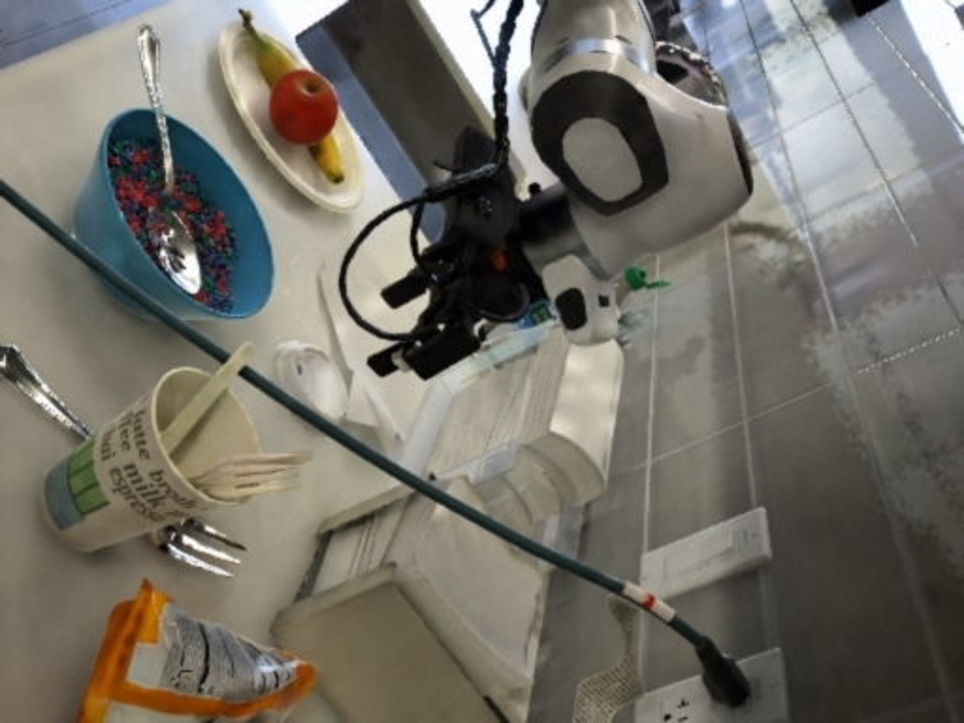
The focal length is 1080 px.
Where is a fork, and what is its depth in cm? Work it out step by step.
Location: (228, 481)
Edges: (239, 455), (243, 496)
Apparent size = sqrt((243 - 239)^2 + (496 - 455)^2) = 41 px
True size: about 2.4 cm
Depth = focal length * true size / apparent size = 1080 * 2.4 / 41 = 63.2 cm
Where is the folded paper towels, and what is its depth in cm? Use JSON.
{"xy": [595, 398], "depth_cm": 102.7}
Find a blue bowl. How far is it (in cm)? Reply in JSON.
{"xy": [247, 294], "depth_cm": 86.1}
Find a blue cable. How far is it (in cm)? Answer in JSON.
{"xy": [385, 462], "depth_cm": 68.8}
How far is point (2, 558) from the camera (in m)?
0.617
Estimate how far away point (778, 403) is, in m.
1.015
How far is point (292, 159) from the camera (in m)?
1.143
